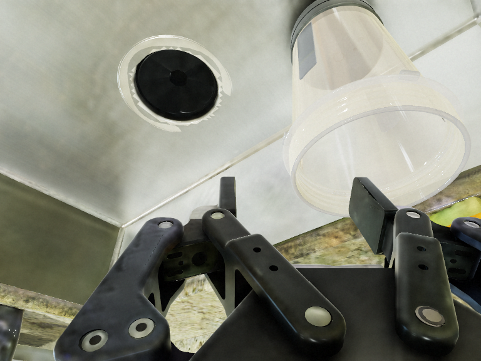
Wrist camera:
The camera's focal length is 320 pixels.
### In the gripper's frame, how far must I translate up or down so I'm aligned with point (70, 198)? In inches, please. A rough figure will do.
Move the gripper 6 in down.

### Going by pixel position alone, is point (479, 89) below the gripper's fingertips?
No.

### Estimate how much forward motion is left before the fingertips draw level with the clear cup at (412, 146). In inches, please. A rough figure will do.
I'd say 2 in.

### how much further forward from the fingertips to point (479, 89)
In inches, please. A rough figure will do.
About 4 in along the axis.

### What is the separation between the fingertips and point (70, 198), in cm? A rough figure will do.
Estimated at 41 cm.

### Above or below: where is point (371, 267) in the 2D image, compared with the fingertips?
In the 2D image, point (371, 267) is below the fingertips.

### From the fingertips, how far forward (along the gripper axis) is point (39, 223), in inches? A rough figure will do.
I'd say 9 in.

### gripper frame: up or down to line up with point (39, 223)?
Move the gripper down.

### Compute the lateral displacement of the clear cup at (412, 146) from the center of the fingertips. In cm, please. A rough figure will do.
It's 9 cm to the right.

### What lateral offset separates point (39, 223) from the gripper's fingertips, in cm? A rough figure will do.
For point (39, 223): 29 cm to the left.

